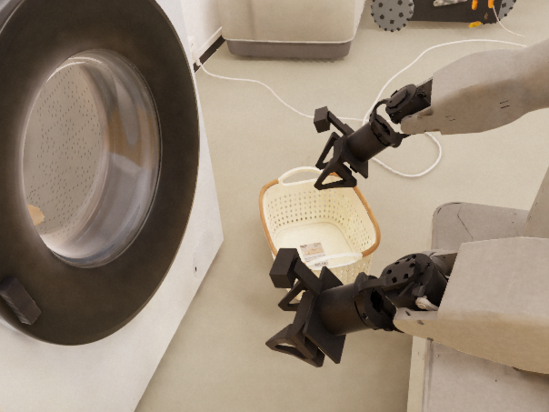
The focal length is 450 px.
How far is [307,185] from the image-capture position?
1115 millimetres

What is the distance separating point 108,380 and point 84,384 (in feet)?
0.207

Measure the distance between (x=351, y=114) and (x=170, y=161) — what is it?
0.967m

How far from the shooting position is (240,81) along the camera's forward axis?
1.845m

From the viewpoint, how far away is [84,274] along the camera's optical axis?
0.595 meters

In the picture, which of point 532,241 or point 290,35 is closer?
point 532,241

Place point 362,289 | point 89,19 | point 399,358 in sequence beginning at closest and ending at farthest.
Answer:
point 362,289
point 89,19
point 399,358

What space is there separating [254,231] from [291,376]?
415 millimetres

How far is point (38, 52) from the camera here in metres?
0.453

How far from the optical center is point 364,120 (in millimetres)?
1533

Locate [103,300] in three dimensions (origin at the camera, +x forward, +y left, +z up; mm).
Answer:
(616, 236, -130)

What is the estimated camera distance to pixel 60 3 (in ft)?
1.532

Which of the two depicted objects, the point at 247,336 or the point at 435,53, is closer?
the point at 247,336

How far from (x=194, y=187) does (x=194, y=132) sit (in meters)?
0.102

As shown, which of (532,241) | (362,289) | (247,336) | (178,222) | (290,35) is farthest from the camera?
(290,35)

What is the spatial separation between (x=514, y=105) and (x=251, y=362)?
0.646m

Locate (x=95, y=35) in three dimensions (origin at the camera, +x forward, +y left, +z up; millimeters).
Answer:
(549, 217, 206)

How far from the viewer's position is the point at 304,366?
0.882 metres

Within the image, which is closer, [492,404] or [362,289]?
[362,289]

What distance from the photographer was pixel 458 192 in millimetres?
1246

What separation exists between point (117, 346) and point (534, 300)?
0.593 metres

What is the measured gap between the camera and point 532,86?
641 millimetres

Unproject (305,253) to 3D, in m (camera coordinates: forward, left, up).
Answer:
(1.096, -0.076, -0.115)
